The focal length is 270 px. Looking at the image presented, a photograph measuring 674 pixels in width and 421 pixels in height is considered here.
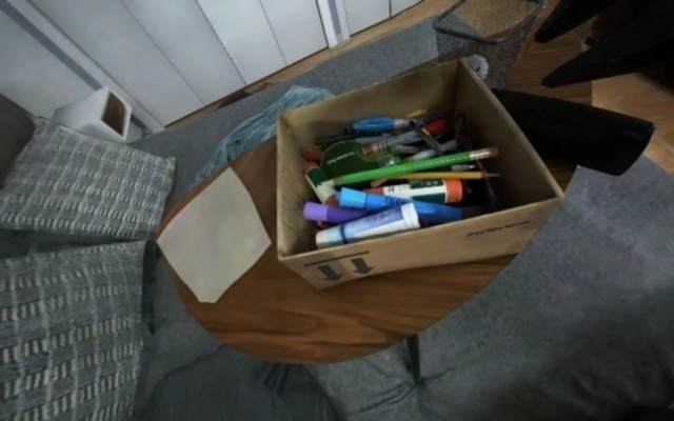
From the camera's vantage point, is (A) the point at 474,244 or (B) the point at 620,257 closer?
(A) the point at 474,244

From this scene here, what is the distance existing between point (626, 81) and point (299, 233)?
2.041 m

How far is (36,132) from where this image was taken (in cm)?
95.6

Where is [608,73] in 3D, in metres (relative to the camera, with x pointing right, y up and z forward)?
(0.161, 0.081, 0.159)

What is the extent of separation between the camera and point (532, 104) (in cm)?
29.4

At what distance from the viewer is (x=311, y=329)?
0.299 meters

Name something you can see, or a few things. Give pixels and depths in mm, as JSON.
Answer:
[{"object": "red striped white marker", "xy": [395, 140], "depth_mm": 333}, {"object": "wire mesh basket", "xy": [461, 36], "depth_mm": 320}, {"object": "beige sheet", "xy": [205, 265], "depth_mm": 378}]

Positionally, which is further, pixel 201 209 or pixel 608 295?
pixel 608 295

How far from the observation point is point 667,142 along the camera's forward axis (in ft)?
3.980

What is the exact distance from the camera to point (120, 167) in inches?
39.62

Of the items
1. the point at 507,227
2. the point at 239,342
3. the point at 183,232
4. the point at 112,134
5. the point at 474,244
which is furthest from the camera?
the point at 112,134

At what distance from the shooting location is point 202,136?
1270mm

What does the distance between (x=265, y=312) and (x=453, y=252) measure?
22.3cm

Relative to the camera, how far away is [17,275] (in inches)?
23.24

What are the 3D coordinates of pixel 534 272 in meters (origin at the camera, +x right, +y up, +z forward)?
(0.505, -0.158, 0.688)

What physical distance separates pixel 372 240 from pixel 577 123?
0.827 ft

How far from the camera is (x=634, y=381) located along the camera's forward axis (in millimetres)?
579

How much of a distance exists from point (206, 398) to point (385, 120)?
30.91 inches
